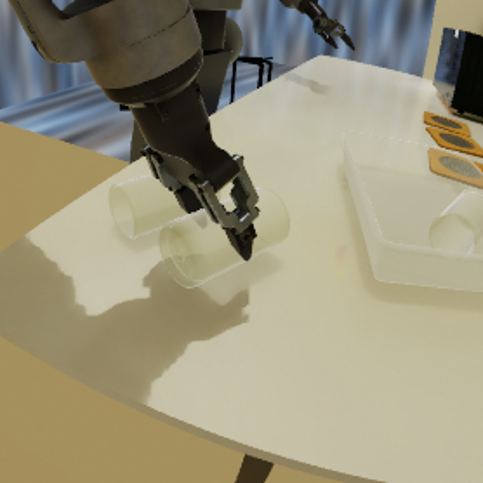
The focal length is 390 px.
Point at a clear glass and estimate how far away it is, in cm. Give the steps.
Pixel: (209, 254)
Endpoints: (181, 217), (211, 277)
Span in the image = √((211 - 181)² + (277 - 217)²) = 67 px
True span ≈ 5.9 cm
Distance = focal length · true span / span in the image = 390 · 5.9 / 67 = 34.3 cm
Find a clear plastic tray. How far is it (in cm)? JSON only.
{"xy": [390, 221], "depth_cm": 48.5}
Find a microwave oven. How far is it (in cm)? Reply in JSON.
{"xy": [461, 77], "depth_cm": 101.6}
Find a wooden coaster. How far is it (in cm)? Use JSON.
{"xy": [442, 141], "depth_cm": 79.8}
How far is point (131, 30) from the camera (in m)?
0.185
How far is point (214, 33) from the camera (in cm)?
80.4
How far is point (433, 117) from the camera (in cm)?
99.6
